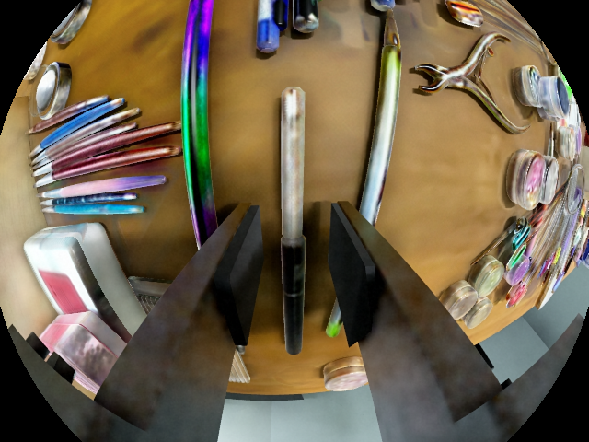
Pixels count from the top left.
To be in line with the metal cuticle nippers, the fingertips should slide 69 mm to the right.
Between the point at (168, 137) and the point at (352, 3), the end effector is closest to the point at (168, 137).
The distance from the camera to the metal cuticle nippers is 60 mm.
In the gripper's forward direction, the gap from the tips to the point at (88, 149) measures 8 mm.
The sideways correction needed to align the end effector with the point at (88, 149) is 107 mm to the left.
